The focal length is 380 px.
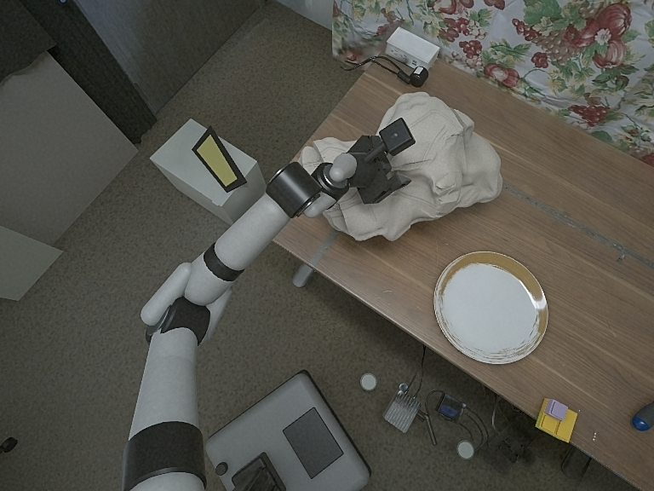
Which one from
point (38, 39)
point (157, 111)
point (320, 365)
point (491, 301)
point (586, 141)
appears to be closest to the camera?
point (491, 301)

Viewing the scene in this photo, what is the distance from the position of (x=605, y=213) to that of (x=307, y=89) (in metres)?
1.652

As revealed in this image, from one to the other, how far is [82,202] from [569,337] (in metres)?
2.126

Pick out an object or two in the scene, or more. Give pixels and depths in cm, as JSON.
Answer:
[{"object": "white box", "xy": [207, 170], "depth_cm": 166.4}, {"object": "white plate", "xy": [496, 329], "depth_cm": 88.9}]

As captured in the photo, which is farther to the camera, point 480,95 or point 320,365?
point 320,365

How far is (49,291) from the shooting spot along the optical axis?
183.7 cm

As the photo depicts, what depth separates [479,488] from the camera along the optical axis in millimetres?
1552

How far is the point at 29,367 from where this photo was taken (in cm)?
173.3

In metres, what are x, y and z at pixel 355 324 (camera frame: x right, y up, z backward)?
(0.132, -0.366, -1.759)

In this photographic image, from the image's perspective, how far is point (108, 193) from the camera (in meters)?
1.989

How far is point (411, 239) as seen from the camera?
0.963 m

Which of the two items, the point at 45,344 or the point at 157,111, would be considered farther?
the point at 157,111

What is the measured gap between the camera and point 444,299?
910 millimetres

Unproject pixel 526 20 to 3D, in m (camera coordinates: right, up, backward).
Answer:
(0.470, 0.529, -0.893)

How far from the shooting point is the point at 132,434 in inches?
17.46

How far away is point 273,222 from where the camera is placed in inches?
21.13

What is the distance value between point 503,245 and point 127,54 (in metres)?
1.838

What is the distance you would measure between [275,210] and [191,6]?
1.918m
